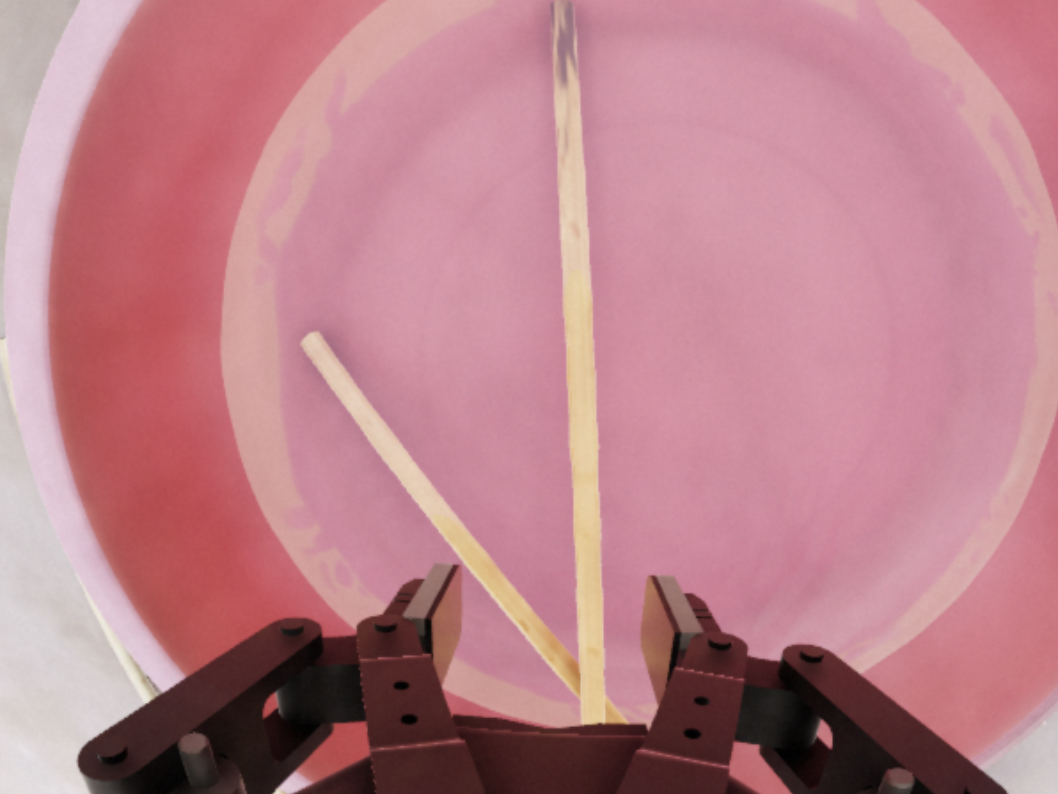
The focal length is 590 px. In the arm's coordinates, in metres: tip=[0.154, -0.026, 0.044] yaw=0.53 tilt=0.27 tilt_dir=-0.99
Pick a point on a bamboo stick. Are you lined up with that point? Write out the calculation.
Bamboo stick: at (583, 318)
Spot straight below the gripper: (556, 458)
Offset right in the image ≈ 0.007 m
Offset up in the image ≈ 0.059 m
Image right, in the arm's axes = (cos(yaw), sin(yaw)) = (cos(0.53), sin(0.53)) = (0.863, 0.506)
Image up, in the arm's axes = (-sin(yaw), cos(yaw)) = (-0.506, 0.863)
Move = offset right * image right + offset up * image up = 0.007 * (0.863, 0.506) + 0.059 * (-0.506, 0.863) = (-0.024, 0.054) m
Target = tip + move = (0.154, -0.026) + (-0.024, 0.054) = (0.130, 0.028) m
Distance to move = sqrt((-0.024)^2 + 0.054^2) = 0.059 m
Lined up (within 0.02 m)? 0.059 >= 0.02, so no
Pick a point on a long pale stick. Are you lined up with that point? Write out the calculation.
Long pale stick: at (549, 642)
Spot straight below the gripper: (556, 458)
Offset right in the image ≈ 0.001 m
Offset up in the image ≈ -0.077 m
Image right, in the arm's axes = (cos(yaw), sin(yaw)) = (cos(0.53), sin(0.53)) = (0.863, 0.506)
Image up, in the arm's axes = (-sin(yaw), cos(yaw)) = (-0.506, 0.863)
Move = offset right * image right + offset up * image up = 0.001 * (0.863, 0.506) + (-0.077) * (-0.506, 0.863) = (0.040, -0.066) m
Target = tip + move = (0.154, -0.026) + (0.040, -0.066) = (0.194, -0.092) m
Distance to move = sqrt(0.040^2 + (-0.066)^2) = 0.077 m
Lined up (within 0.02 m)? 0.077 >= 0.02, so no
